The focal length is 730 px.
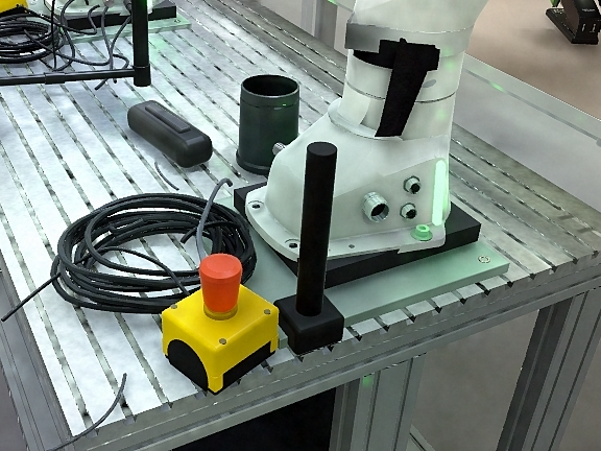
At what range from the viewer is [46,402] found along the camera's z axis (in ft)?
4.428

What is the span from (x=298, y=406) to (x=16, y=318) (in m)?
0.669

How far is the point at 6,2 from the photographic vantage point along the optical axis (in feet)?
4.243

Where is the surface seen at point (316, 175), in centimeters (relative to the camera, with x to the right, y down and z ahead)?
(1.2, -3.8, 56.9)

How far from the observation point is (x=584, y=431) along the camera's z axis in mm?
1562

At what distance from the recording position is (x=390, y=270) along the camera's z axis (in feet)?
2.432

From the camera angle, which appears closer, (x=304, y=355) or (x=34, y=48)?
(x=304, y=355)

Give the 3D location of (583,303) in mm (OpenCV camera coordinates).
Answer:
(326, 90, 865)

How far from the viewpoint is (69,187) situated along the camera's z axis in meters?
0.860

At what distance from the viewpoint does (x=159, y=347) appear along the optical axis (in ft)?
2.118

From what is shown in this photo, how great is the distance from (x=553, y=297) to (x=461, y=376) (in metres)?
0.898

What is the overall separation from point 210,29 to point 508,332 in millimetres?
1023

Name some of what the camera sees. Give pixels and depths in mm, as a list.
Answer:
- black stapler (573, 25): 939 mm
- emergency stop button (241, 323): 599 mm
- black elongated box (168, 132): 911 mm

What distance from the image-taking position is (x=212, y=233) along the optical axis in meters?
0.740

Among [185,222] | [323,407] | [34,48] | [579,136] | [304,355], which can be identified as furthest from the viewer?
[579,136]

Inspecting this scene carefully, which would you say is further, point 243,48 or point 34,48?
point 243,48

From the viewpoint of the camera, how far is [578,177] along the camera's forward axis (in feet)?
8.132

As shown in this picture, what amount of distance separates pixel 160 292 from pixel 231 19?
83.3 centimetres
